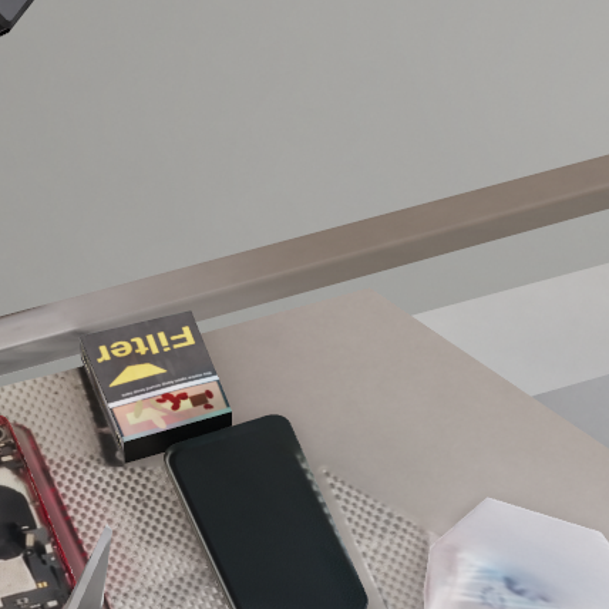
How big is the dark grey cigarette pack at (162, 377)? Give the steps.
Real size ≈ 7.3 cm
Endpoints: (99, 403), (210, 359)
Apparent size = √((210 − 99)² + (403 − 359)²) = 119 px
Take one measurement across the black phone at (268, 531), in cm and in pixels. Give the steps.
Real size ≈ 8.1 cm
Endpoints: (205, 559), (327, 505)
Apparent size = √((327 − 205)² + (559 − 505)²) = 133 px
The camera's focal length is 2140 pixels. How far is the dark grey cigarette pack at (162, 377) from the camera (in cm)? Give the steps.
Distance from the camera = focal length × real size ÷ apparent size = 2140 × 7.3 ÷ 119 = 131.3 cm
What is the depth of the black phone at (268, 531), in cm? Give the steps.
Distance from the camera = focal length × real size ÷ apparent size = 2140 × 8.1 ÷ 133 = 130.3 cm
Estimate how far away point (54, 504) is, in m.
1.28
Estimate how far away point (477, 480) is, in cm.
131.7
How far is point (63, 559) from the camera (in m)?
1.24
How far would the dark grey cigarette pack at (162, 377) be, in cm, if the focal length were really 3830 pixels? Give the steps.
Distance from the camera = focal length × real size ÷ apparent size = 3830 × 7.3 ÷ 119 = 234.9 cm
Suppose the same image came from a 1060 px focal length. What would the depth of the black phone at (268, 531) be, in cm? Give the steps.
Distance from the camera = focal length × real size ÷ apparent size = 1060 × 8.1 ÷ 133 = 64.6 cm
